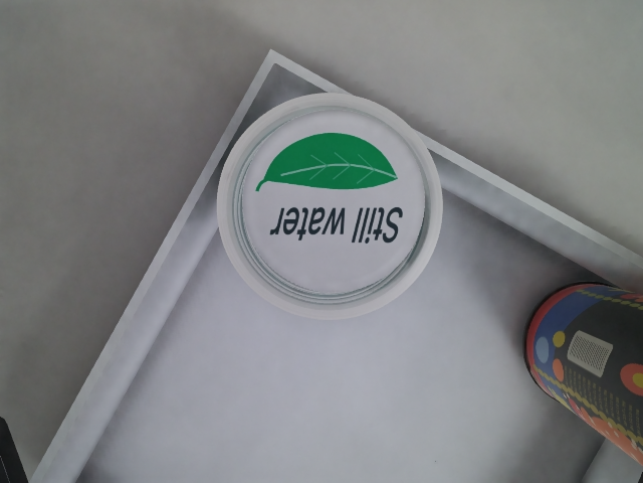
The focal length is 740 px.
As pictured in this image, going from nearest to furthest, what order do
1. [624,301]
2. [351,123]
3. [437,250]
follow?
1. [351,123]
2. [624,301]
3. [437,250]

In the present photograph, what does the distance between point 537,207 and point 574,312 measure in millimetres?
59

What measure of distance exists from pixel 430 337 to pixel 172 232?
0.13 metres

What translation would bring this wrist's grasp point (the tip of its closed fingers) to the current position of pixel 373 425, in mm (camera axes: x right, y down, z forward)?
(20, 56, 203)

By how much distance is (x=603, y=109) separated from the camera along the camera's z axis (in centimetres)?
31.5

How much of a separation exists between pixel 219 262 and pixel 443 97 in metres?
0.12

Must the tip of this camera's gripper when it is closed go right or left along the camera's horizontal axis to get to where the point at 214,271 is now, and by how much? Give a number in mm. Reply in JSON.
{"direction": "left", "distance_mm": 47}

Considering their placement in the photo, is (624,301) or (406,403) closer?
(624,301)

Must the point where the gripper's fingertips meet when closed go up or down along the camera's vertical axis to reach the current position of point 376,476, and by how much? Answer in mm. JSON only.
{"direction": "down", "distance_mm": 78}

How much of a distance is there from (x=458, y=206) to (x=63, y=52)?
18.0 centimetres

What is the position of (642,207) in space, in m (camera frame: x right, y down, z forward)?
(0.138, -0.014, 0.316)

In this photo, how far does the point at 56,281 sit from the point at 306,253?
0.22 m

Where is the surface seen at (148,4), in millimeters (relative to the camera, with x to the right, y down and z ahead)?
(-74, -101, 313)

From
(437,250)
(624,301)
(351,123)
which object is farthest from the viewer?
(437,250)

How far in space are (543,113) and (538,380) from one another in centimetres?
11.4

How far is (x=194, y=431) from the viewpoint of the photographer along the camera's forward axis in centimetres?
31.5

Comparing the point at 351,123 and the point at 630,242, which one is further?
the point at 630,242

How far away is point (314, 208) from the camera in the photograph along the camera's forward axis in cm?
12.5

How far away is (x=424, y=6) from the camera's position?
31.3 centimetres

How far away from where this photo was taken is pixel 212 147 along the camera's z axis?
31.5 centimetres

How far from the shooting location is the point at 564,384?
264 millimetres

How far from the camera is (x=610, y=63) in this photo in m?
0.31

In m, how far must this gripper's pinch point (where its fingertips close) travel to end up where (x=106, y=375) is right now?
0.16

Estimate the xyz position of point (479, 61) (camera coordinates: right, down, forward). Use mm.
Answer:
(67, -76, 314)

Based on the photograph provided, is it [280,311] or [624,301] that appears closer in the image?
[624,301]

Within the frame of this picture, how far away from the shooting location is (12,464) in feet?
0.32

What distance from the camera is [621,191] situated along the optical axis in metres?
0.32
